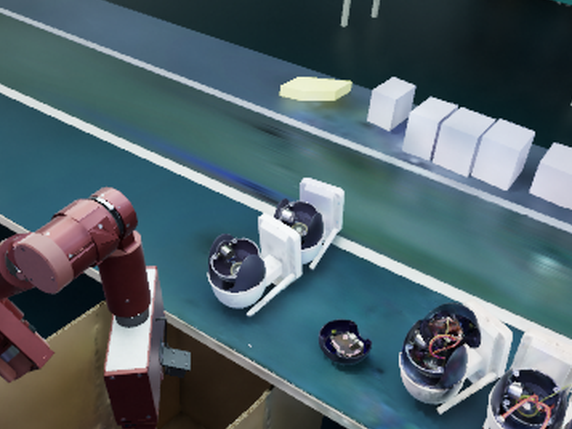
> Is the white base housing located at [537, 376] more in the foreground than the dark rounded cover located at [345, 336]? Answer yes or no.
yes
> Which of the two, the spot at [193, 143] or the spot at [119, 263], is further from the camera?
the spot at [193, 143]
> Out of the spot at [68, 189] and the spot at [319, 300], which is closer in?
the spot at [319, 300]
> distance from camera to the spot at [98, 229]? Measure in cm. No need to be exact.
56 cm
> Identify the one closer to the camera: the spot at [354, 268] or the spot at [420, 135].
the spot at [354, 268]
> Distance from the white base housing located at [537, 376] to the spot at [68, 189]? Measure in cm. No need to be exact.
121 cm
> Next, the distance between the spot at [420, 135] and the dark rounded cover located at [345, 336]. Measure in cm. No need to be exact.
88 cm
